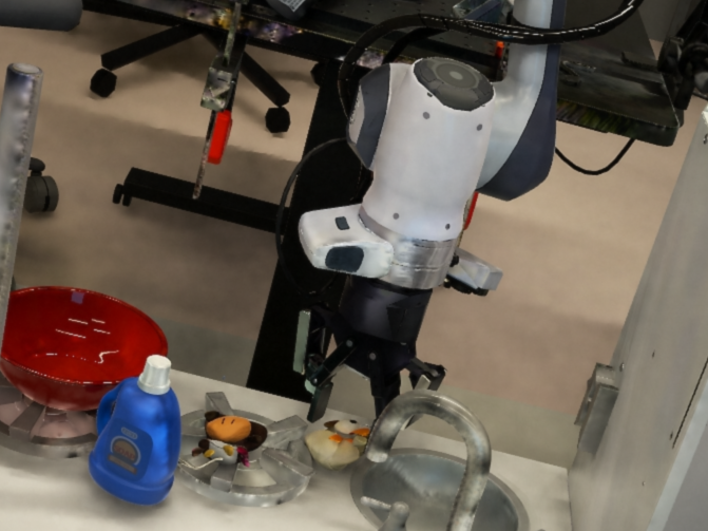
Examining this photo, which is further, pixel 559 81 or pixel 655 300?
pixel 559 81

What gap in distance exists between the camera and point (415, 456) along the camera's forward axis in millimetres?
1429

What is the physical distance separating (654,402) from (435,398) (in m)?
0.175

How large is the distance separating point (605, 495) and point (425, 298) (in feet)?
0.740

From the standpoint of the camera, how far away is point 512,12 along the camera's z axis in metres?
1.361

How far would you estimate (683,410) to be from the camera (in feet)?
3.695

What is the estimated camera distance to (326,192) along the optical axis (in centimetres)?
163.1

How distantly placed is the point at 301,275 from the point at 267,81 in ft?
5.248

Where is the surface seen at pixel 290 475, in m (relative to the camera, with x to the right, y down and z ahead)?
(-0.054, 0.179, 1.316)

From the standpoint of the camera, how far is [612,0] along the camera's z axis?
6.115 ft

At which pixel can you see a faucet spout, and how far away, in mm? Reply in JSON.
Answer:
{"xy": [467, 489], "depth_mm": 1210}

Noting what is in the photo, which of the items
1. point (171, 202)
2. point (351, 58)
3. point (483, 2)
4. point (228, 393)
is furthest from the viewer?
point (171, 202)

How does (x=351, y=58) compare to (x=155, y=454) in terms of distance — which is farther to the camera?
(x=351, y=58)

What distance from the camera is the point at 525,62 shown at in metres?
1.327

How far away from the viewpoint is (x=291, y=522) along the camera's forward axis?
1.290 m

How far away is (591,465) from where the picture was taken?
4.516 feet

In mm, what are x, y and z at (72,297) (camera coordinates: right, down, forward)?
(-252, 28, 1388)

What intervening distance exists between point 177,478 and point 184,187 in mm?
1464

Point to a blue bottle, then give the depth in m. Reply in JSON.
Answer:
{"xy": [145, 430], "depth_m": 1.222}
